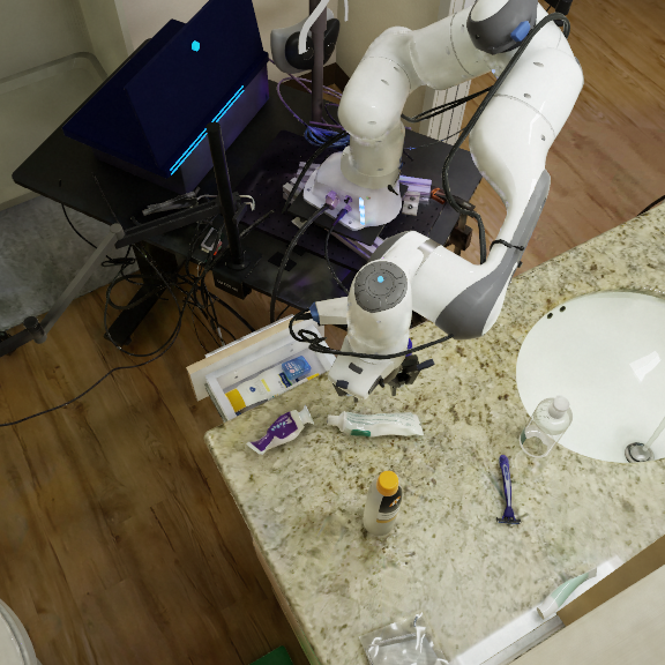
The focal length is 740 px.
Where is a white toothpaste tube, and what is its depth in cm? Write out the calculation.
Location: (355, 428)
Edges: (338, 423), (421, 425)
Size in pixels = √((421 - 338)² + (425 - 423)²) = 83 px
True size ≈ 14.7 cm
Depth = focal length × true size / size in pixels = 740 × 14.7 / 83 = 131.1 cm
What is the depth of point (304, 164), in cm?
174.0
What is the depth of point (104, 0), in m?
2.411
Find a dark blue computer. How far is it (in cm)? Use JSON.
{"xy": [165, 110], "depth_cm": 157.4}
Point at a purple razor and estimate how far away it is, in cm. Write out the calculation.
Location: (505, 461)
Edges: (509, 459), (509, 522)
Size in pixels = 522 - 459 = 63 px
True size ≈ 11.0 cm
Depth = focal length × true size / size in pixels = 740 × 11.0 / 63 = 129.2 cm
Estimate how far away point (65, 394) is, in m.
2.293
